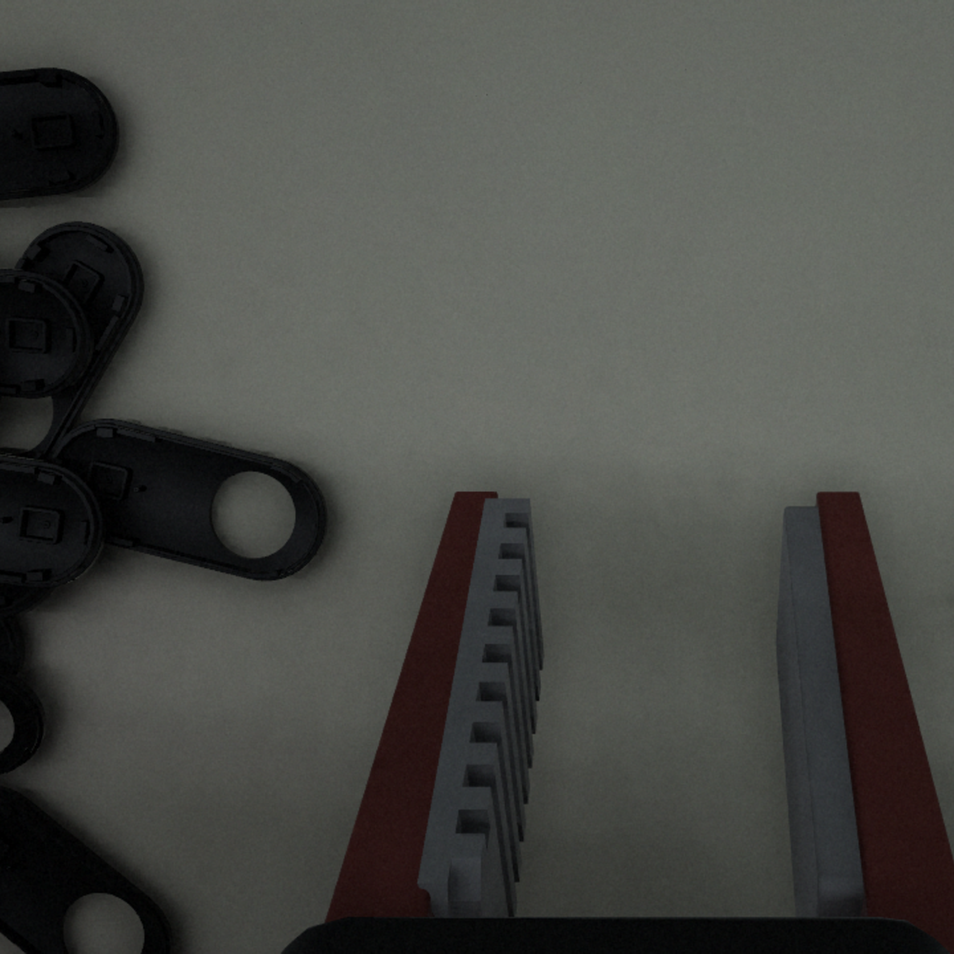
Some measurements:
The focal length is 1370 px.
<question>How far is the black shell seen at [47, 138] from me, looking through this camera?
[a] 0.086 metres [b] 0.154 metres</question>
<answer>b</answer>
<question>How far forward along the approach axis does the spot at [826, 284] sit relative to the gripper's fingertips?
[a] 0.041 metres [b] 0.065 metres</question>
<answer>a</answer>
<question>Measure the sideways offset of the black shell seen at [47, 138] from the jaws.
[a] left by 0.069 metres [b] right by 0.069 metres</question>
<answer>a</answer>
<question>How far left/right must the TCP travel to sit in line with the spot at [826, 284]?</question>
<answer>right by 0.019 metres</answer>
